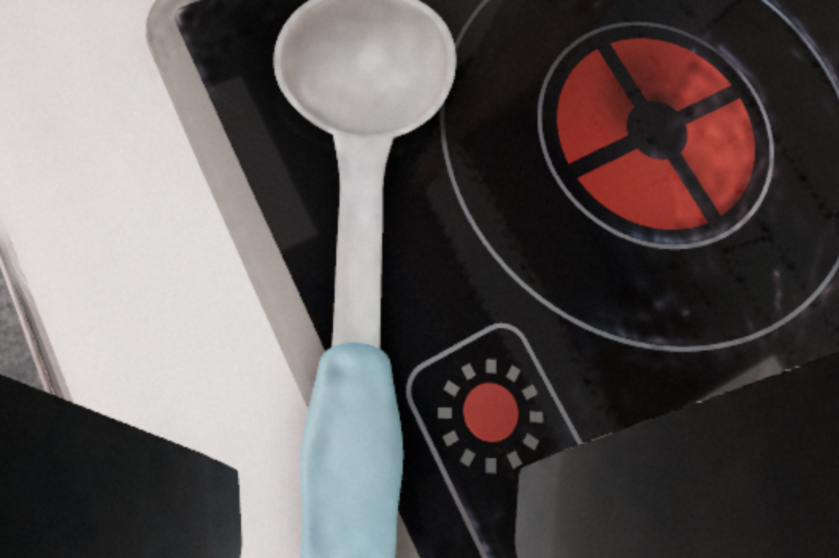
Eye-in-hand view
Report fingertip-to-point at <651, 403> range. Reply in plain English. approx 85 mm
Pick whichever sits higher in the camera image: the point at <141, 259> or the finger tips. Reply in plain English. In the camera image, the point at <141, 259> appears higher than the finger tips.
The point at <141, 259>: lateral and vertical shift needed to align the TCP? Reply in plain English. Approximately 51 mm left and 8 mm up.
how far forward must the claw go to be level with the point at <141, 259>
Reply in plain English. Around 65 mm forward.
